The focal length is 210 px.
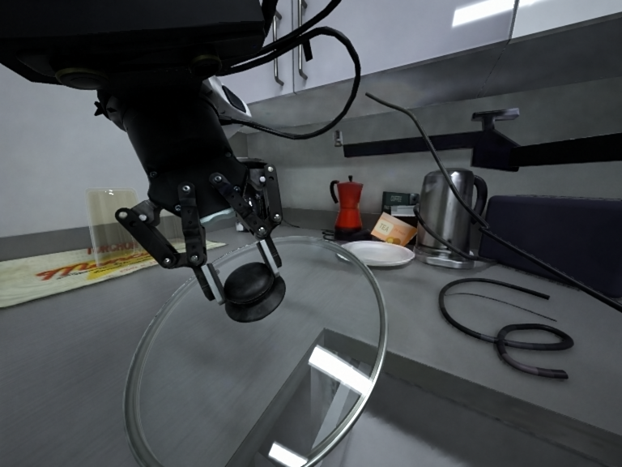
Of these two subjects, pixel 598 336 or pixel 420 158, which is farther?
pixel 420 158

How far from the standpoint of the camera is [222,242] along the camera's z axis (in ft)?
2.685

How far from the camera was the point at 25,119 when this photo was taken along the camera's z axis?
52.4cm

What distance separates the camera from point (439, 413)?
0.390 metres

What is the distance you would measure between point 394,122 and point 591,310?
725 millimetres

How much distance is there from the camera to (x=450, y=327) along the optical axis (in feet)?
1.118

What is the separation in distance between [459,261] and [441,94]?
50.7cm

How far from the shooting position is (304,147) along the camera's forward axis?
0.993m

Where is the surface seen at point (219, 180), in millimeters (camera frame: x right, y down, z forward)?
(-78, -45, 176)

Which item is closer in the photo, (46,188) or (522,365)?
(522,365)

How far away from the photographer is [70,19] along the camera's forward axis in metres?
0.093

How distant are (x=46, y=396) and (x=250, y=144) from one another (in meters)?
1.134

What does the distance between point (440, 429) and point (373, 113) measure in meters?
0.930

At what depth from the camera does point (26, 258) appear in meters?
0.538

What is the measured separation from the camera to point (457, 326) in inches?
13.06

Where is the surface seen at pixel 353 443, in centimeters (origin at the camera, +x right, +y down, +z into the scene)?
(7.1, 35.1, 34.5)

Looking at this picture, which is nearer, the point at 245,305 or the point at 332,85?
the point at 245,305
